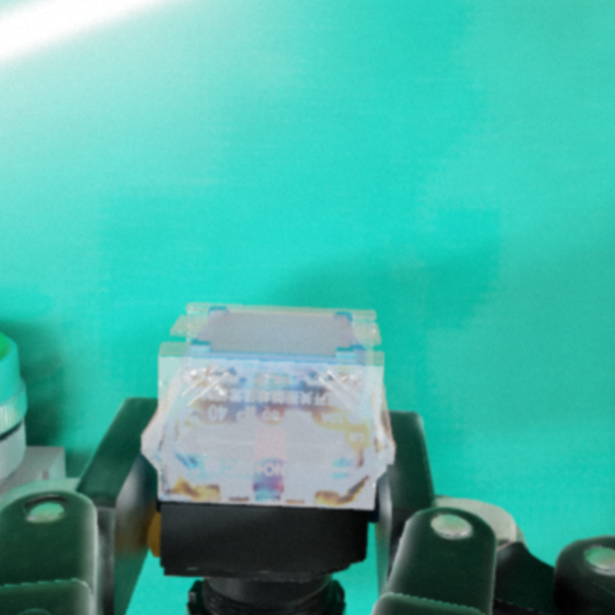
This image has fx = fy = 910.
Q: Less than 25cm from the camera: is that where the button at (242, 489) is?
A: Yes.
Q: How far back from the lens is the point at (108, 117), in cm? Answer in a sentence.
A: Seen from the camera, the point at (108, 117) lies at a depth of 17.9cm.
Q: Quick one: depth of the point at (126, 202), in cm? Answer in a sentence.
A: Measured from the camera, the point at (126, 202) is 18.4cm away.
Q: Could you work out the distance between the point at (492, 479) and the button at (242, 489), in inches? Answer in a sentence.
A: The 3D distance between the point at (492, 479) and the button at (242, 489) comes to 3.1in.
